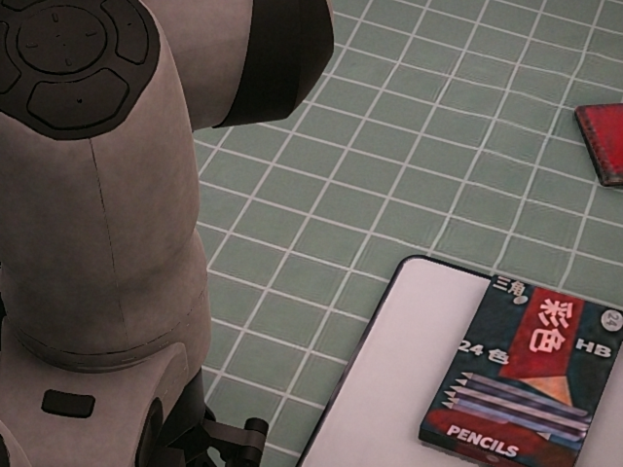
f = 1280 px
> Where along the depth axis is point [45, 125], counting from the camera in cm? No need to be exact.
The depth is 44 cm.
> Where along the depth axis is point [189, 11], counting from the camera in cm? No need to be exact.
The depth is 53 cm.
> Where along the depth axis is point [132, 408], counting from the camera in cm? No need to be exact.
The depth is 52 cm.
